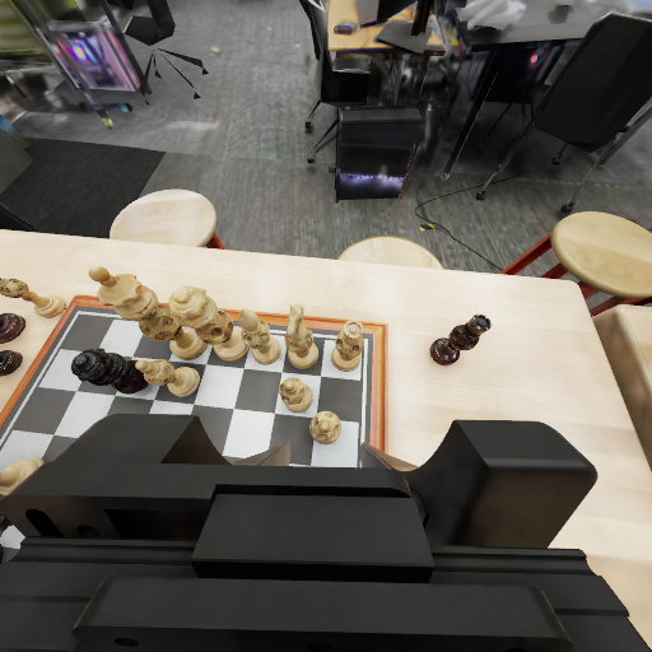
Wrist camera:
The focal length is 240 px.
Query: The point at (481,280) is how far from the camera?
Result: Around 12.5 inches
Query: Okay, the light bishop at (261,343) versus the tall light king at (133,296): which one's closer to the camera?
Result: The tall light king
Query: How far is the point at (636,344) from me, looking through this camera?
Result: Around 11.0 inches
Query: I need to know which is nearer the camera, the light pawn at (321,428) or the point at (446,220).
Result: The light pawn at (321,428)
